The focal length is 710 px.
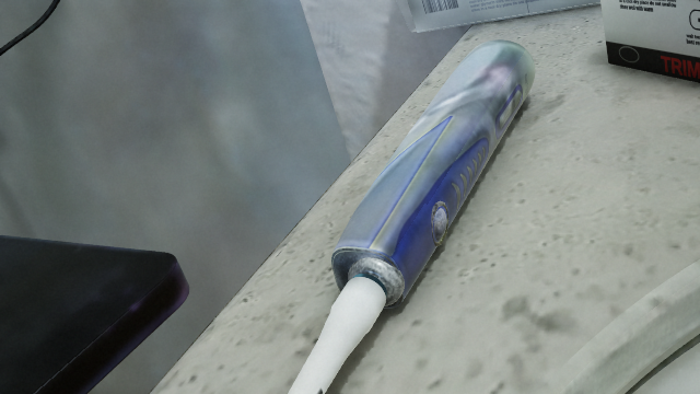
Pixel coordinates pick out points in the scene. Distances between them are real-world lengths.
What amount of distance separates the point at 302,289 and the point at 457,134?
7.5 centimetres

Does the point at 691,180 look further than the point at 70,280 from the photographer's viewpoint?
No

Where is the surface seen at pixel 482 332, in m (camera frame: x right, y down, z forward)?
(0.035, 0.035, 0.185)

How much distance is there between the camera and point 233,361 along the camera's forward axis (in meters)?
0.205

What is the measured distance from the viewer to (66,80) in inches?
37.99

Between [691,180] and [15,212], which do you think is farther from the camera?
[15,212]

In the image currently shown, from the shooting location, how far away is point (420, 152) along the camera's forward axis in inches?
9.24

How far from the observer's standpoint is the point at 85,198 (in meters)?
1.085

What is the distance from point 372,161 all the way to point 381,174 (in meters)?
0.071

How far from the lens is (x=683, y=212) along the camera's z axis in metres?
0.206

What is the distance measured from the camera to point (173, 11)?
0.825 meters

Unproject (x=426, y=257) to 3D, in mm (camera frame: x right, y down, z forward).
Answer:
(23, 18, 211)

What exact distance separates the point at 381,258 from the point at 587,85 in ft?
0.528

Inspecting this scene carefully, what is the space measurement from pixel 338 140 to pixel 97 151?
1.305 ft

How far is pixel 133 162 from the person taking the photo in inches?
39.11

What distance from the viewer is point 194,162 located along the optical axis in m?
0.942

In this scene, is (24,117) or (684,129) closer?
(684,129)
